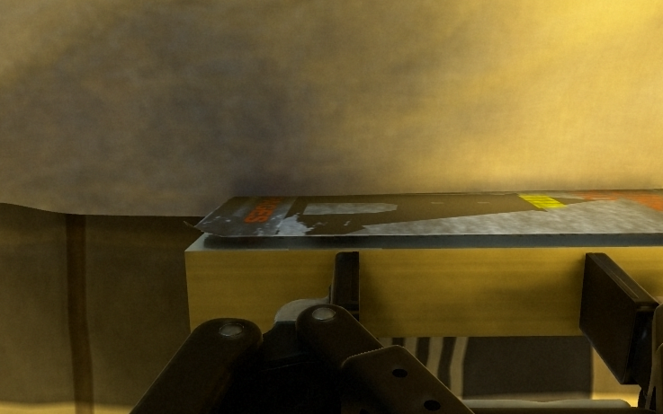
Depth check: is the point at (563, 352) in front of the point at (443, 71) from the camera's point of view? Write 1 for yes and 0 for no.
0
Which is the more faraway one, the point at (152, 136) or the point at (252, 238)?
the point at (152, 136)
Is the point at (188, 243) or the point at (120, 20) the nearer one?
the point at (120, 20)
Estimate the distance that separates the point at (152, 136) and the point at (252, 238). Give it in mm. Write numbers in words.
fifty-six millimetres
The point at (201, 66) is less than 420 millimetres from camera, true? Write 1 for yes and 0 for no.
1
